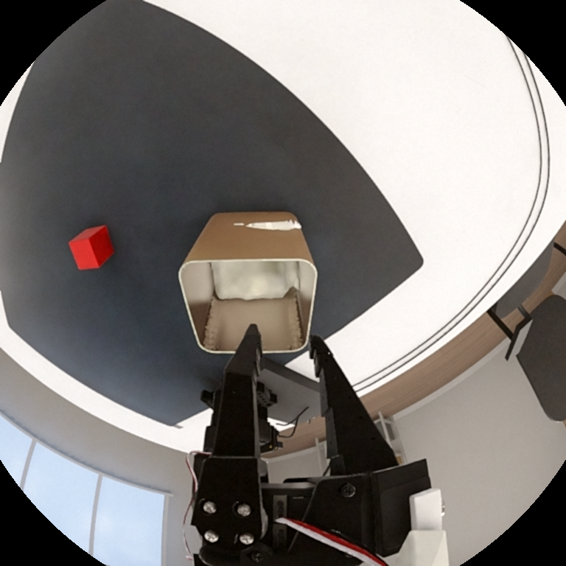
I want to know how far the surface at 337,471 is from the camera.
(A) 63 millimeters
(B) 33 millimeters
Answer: A
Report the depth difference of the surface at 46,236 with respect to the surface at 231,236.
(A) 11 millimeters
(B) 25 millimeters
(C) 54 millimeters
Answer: B
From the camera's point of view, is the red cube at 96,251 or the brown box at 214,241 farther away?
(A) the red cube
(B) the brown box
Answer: A
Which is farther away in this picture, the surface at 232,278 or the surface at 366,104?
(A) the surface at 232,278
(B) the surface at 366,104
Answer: A
